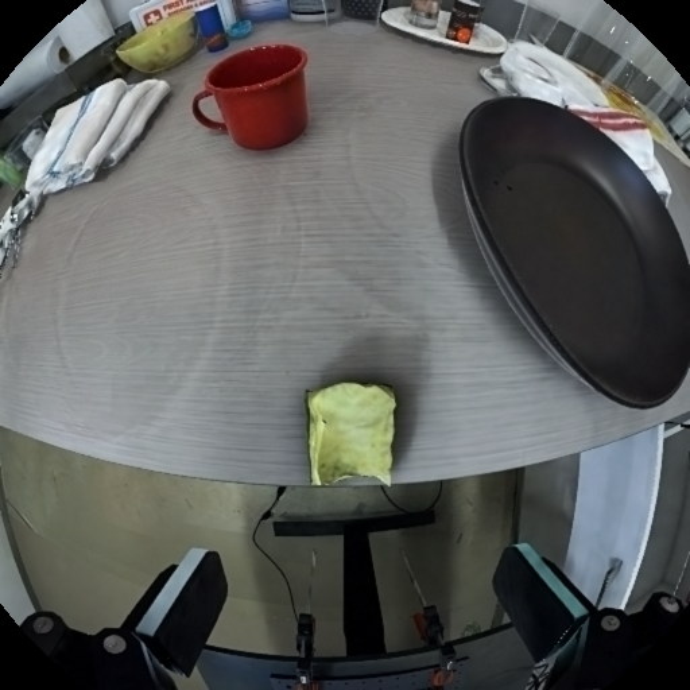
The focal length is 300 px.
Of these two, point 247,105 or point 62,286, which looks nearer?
point 247,105

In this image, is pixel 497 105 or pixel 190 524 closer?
pixel 497 105

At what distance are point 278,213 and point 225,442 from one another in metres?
0.18

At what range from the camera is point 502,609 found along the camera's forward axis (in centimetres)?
86.7

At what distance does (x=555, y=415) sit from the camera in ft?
0.63

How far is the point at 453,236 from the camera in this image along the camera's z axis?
8.55 inches

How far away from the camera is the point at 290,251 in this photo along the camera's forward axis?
0.703 feet

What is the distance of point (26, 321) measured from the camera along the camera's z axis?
0.680 feet

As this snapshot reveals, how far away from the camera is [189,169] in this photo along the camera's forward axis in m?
0.23

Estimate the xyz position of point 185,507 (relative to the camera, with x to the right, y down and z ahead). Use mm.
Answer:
(-687, 699, 1017)

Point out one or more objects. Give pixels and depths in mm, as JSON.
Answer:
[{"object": "folded towel", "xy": [136, 95], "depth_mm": 212}, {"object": "red mug", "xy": [245, 81], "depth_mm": 199}, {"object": "black frying pan", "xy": [566, 220], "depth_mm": 216}, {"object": "yellow bowl", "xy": [169, 61], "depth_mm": 261}, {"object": "yellow green sponge", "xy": [340, 431], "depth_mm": 174}]

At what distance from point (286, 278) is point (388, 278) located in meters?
0.07

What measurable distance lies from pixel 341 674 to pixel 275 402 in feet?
1.49

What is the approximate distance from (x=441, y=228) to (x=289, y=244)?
0.12 meters

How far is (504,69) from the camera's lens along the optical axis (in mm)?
224

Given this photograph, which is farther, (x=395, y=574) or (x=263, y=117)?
(x=395, y=574)

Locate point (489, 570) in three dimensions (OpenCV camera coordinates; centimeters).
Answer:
(65.8, 102.6, 96.1)

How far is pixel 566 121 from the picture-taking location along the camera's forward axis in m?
0.20
